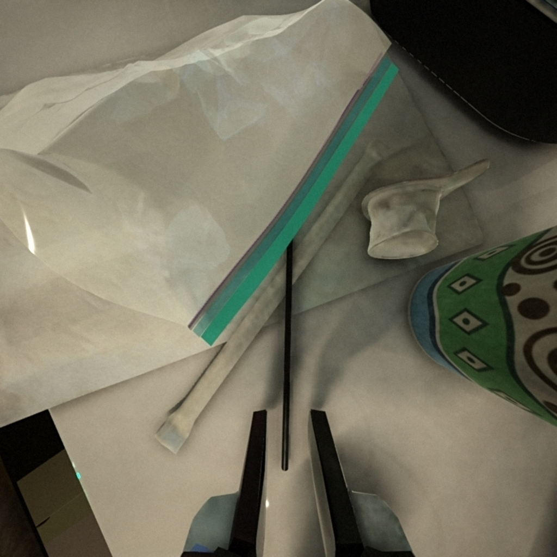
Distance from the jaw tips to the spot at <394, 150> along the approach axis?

2.1 inches forward.

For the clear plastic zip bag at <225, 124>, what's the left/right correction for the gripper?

My estimate is 1.0 inches left.

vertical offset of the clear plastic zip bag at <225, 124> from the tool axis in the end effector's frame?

The gripper should go 5.1 inches up.

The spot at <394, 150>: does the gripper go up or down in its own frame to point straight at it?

It's up in the gripper's frame.

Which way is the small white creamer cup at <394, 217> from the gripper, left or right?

I'm going with right.

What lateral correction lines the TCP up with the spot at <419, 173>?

3.2 inches right, more or less.

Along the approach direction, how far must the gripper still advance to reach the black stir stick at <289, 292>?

Around 0.9 inches to go.

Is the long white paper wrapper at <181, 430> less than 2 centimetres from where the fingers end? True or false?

false

